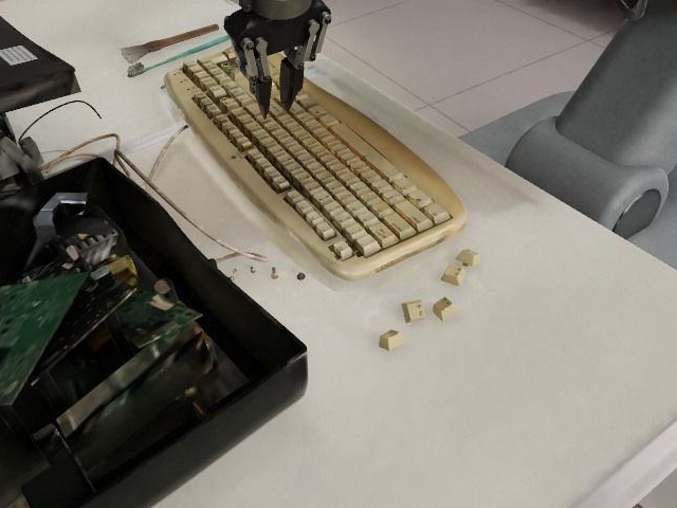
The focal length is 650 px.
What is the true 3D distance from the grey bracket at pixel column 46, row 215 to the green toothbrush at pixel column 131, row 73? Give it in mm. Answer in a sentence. I'd say 378 millimeters.
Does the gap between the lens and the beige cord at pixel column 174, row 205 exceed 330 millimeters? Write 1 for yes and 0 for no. 1
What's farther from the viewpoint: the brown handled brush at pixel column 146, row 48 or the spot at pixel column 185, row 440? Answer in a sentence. The brown handled brush at pixel column 146, row 48 is further away.
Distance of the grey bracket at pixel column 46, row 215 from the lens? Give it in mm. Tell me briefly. 557 millimeters from the camera.
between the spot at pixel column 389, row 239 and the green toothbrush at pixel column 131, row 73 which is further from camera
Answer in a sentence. I think the green toothbrush at pixel column 131, row 73.
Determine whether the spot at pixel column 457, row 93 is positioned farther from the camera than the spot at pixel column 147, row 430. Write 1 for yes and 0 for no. 1
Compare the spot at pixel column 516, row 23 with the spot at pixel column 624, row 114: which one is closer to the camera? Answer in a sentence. The spot at pixel column 624, row 114 sits closer.
